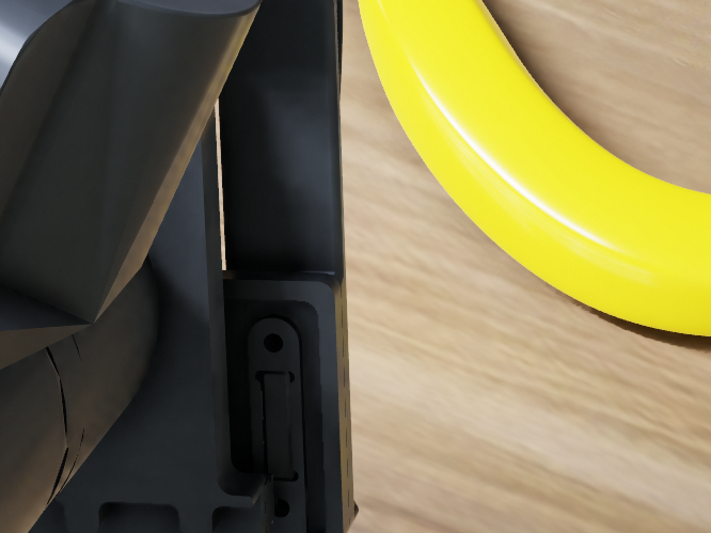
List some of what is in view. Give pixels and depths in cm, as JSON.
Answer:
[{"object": "yellow banana", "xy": [577, 219], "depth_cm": 89.0}]

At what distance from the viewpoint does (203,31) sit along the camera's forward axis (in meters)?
0.492

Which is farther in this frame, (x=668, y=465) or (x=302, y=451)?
(x=668, y=465)

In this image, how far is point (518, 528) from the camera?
2.936ft

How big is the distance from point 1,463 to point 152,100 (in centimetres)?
6.3

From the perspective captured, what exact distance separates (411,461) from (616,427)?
0.051 metres

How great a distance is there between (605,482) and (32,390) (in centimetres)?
37.6

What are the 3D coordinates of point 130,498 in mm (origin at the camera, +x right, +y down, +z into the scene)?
(-38, 39, 618)

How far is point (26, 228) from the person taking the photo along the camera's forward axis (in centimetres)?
49.5

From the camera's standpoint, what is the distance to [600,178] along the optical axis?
894mm

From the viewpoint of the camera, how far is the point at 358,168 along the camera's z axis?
935mm

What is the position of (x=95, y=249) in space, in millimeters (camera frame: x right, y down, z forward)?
(-36, -2, 503)

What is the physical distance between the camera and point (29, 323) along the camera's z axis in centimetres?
49.6

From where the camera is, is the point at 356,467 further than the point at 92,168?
Yes

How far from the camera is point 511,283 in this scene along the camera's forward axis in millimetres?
921

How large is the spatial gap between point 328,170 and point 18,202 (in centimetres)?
13.4

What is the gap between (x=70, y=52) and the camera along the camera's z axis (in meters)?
0.481

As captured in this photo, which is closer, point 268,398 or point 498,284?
point 268,398
